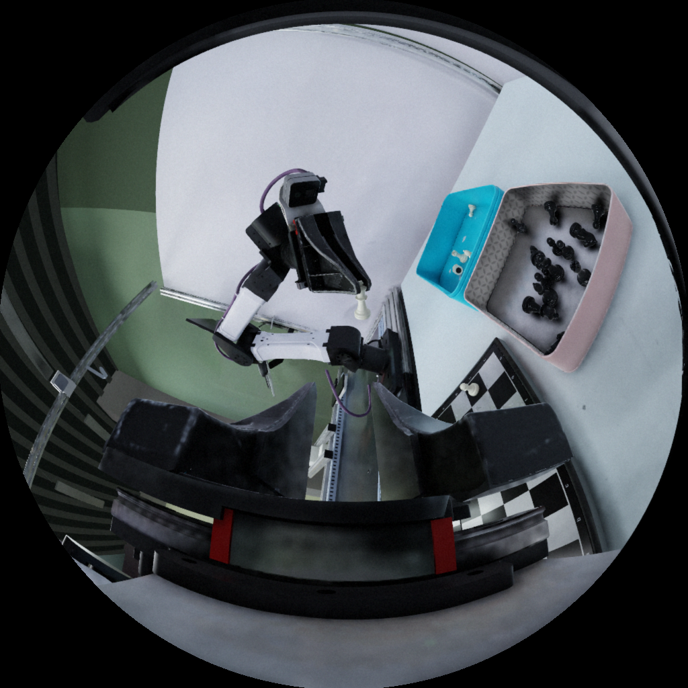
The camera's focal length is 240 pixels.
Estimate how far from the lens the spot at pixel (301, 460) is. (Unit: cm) 10.0
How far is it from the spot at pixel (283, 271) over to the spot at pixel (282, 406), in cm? 34.2
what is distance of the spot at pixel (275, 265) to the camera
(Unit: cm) 37.7
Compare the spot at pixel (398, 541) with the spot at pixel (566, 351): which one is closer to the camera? spot at pixel (398, 541)
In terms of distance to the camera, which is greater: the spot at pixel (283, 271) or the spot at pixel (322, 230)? spot at pixel (283, 271)
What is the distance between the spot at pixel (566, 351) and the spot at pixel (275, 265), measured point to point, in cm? 40.7
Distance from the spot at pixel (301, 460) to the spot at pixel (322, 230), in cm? 27.7
